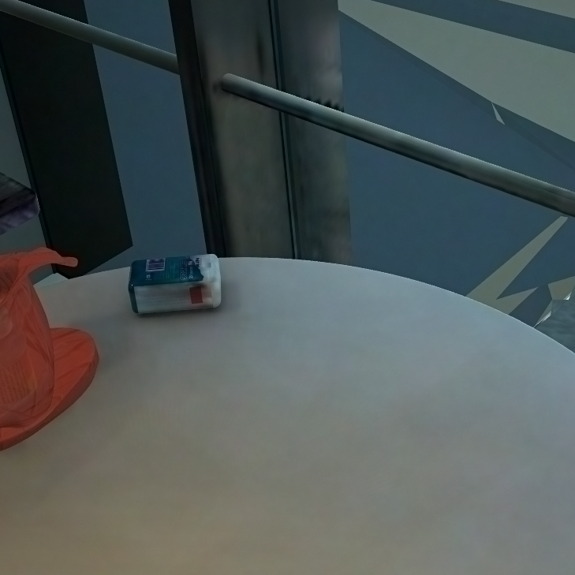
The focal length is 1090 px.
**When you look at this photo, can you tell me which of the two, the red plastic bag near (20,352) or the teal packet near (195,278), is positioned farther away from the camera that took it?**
teal packet

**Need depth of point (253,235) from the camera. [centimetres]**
214.5

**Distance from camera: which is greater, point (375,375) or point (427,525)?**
point (375,375)

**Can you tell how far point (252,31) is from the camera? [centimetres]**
194.0

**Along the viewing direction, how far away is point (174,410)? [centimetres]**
103.6

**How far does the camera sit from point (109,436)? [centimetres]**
101.3

